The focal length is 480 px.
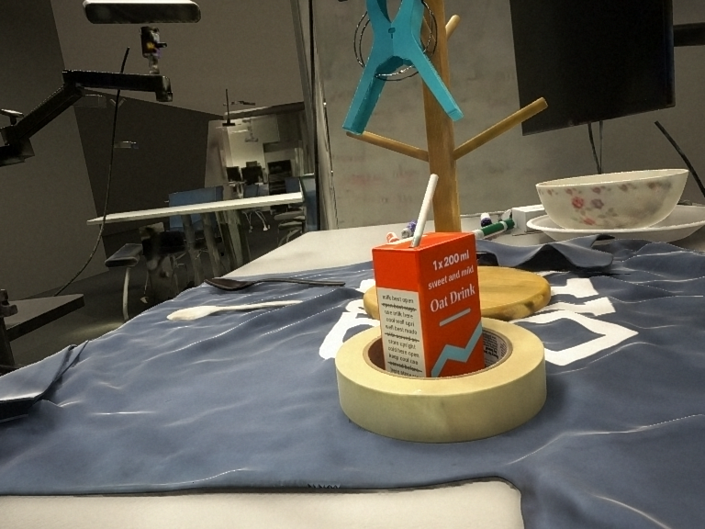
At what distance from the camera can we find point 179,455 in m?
0.23

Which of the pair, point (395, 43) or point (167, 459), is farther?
point (395, 43)

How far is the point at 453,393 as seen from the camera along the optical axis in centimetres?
21.2

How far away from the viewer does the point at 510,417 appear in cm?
22.0

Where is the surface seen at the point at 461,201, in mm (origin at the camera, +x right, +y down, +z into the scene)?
(358, -207, 1595)

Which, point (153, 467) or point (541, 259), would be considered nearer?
point (153, 467)

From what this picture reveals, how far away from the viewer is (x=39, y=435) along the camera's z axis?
267 millimetres

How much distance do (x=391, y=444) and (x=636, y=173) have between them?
64.9cm

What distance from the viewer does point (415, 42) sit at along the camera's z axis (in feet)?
1.02

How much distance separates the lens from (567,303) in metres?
0.38

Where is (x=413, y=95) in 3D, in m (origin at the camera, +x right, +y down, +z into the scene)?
(0.196, -0.544, 1.554)

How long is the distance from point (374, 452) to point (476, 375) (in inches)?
2.34

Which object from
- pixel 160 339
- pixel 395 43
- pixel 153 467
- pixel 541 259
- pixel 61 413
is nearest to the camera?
pixel 153 467

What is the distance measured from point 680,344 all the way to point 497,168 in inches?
52.78

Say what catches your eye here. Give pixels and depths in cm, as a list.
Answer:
- wooden stand (446, 185): 41.3 cm
- light blue clothespin (405, 39): 31.4 cm
- white plastic spoon (189, 316): 47.6 cm
- white bowl (636, 189): 56.2 cm
- dark plastic spoon (239, 286): 59.8 cm

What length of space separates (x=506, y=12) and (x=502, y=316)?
4.581 ft

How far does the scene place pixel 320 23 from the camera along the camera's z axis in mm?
1561

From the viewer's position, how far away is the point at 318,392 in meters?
0.28
